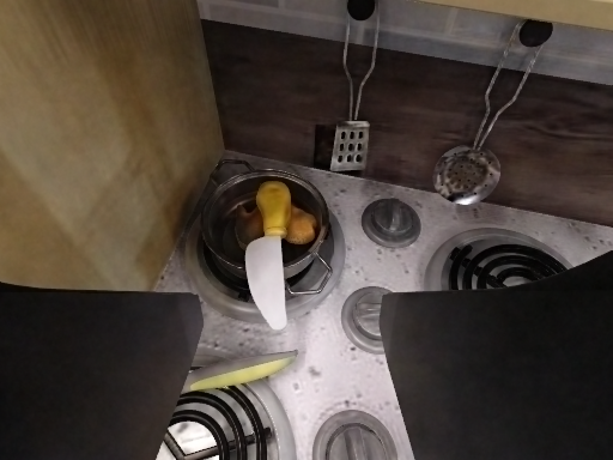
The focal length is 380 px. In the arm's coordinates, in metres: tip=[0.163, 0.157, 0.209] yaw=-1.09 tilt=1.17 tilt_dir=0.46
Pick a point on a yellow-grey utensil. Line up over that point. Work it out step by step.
Yellow-grey utensil: pixel (230, 373)
Where the gripper would land: (291, 417)
Offset right in the image: about -0.039 m
Offset up in the image: about 0.019 m
Image right, in the arm's axes = (cos(yaw), sin(yaw)) = (cos(-1.09), sin(-1.09)) = (0.462, -0.887)
Image up, in the arm's axes = (-sin(yaw), cos(yaw)) = (0.887, 0.462)
Move = offset right * image right + offset up * image up = -0.039 * (0.462, -0.887) + 0.019 * (0.887, 0.462) = (-0.001, 0.043) m
Target = tip + move = (0.163, 0.157) + (-0.001, 0.043) = (0.162, 0.200) m
Distance to move = sqrt((-0.001)^2 + 0.043^2) = 0.043 m
Lined up already (within 0.02 m)? 0.043 >= 0.02, so no
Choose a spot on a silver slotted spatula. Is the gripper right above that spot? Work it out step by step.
Silver slotted spatula: pixel (344, 164)
Where the gripper would land: (291, 417)
Offset right in the image: about 0.043 m
Offset up in the image: about 0.195 m
Image right, in the arm's axes = (cos(yaw), sin(yaw)) = (cos(-1.09), sin(-1.09)) = (0.462, -0.887)
Image up, in the arm's axes = (-sin(yaw), cos(yaw)) = (0.887, 0.462)
Move = offset right * image right + offset up * image up = 0.043 * (0.462, -0.887) + 0.195 * (0.887, 0.462) = (0.193, 0.052) m
Target = tip + move = (0.163, 0.157) + (0.193, 0.052) = (0.356, 0.209) m
Distance to move = sqrt(0.193^2 + 0.052^2) = 0.200 m
Lined up (within 0.02 m)? 0.200 >= 0.02, so no
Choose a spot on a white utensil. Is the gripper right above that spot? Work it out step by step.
White utensil: pixel (267, 259)
Where the gripper would land: (291, 417)
Offset right in the image: about -0.018 m
Offset up in the image: about 0.091 m
Image right, in the arm's axes = (cos(yaw), sin(yaw)) = (cos(-1.09), sin(-1.09)) = (0.462, -0.887)
Image up, in the arm's axes = (-sin(yaw), cos(yaw)) = (0.887, 0.462)
Move = offset right * image right + offset up * image up = -0.018 * (0.462, -0.887) + 0.091 * (0.887, 0.462) = (0.072, 0.058) m
Target = tip + move = (0.163, 0.157) + (0.072, 0.058) = (0.235, 0.215) m
Distance to move = sqrt(0.072^2 + 0.058^2) = 0.092 m
Lined up (within 0.02 m)? 0.092 >= 0.02, so no
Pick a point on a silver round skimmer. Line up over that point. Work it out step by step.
Silver round skimmer: pixel (441, 179)
Where the gripper would land: (291, 417)
Offset right in the image: about 0.126 m
Offset up in the image: about 0.181 m
Image right, in the arm's axes = (cos(yaw), sin(yaw)) = (cos(-1.09), sin(-1.09)) = (0.462, -0.887)
Image up, in the arm's axes = (-sin(yaw), cos(yaw)) = (0.887, 0.462)
Move = offset right * image right + offset up * image up = 0.126 * (0.462, -0.887) + 0.181 * (0.887, 0.462) = (0.219, -0.028) m
Target = tip + move = (0.163, 0.157) + (0.219, -0.028) = (0.382, 0.129) m
Distance to move = sqrt(0.219^2 + (-0.028)^2) = 0.221 m
Lined up already (within 0.02 m)? 0.221 >= 0.02, so no
